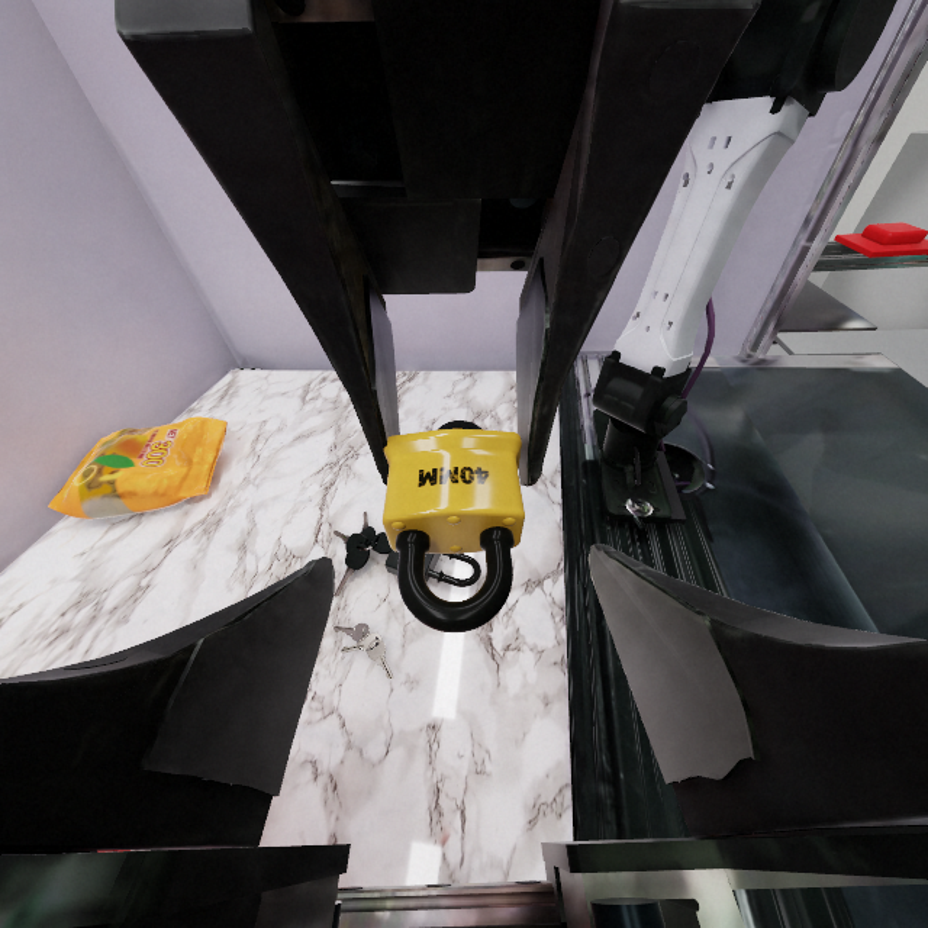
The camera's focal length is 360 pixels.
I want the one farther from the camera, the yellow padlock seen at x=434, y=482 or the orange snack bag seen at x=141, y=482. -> The orange snack bag.
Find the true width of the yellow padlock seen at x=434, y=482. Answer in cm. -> 4.3 centimeters.
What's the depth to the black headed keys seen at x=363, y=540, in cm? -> 42.5 centimeters.
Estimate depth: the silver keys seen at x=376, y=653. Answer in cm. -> 35.0 centimeters.
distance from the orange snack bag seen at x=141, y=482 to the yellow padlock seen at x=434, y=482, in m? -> 0.565 meters.
